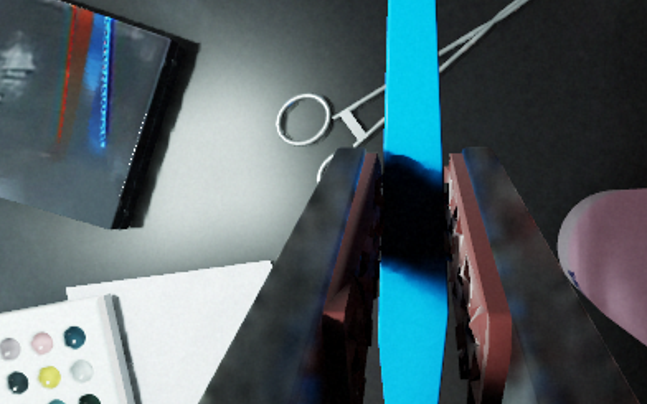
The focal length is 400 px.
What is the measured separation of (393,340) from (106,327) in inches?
5.84

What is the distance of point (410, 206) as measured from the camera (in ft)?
0.238

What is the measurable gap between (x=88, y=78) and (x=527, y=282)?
0.183 metres

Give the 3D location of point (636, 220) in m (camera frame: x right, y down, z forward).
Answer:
(0.086, 0.005, 0.097)

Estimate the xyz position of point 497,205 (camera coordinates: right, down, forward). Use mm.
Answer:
(22, 0, 48)

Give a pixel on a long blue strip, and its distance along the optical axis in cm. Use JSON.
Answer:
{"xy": [408, 221], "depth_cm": 7.3}

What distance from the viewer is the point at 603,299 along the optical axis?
108 mm

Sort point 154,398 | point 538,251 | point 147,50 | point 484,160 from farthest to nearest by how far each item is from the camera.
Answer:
point 154,398 > point 147,50 > point 484,160 > point 538,251

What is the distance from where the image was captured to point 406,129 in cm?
7.1

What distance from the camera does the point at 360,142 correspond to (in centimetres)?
16.1

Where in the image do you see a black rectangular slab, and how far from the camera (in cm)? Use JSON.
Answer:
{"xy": [45, 78], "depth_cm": 17.7}

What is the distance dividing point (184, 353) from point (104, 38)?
5.08 inches

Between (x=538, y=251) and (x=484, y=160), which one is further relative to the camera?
(x=484, y=160)

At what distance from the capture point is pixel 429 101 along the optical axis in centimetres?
7.0

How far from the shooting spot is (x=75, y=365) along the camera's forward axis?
7.37 inches

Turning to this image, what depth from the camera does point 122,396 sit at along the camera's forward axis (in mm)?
186

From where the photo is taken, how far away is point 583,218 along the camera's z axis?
0.127 meters

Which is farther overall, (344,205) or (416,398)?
(416,398)

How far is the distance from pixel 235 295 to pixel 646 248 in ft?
0.484
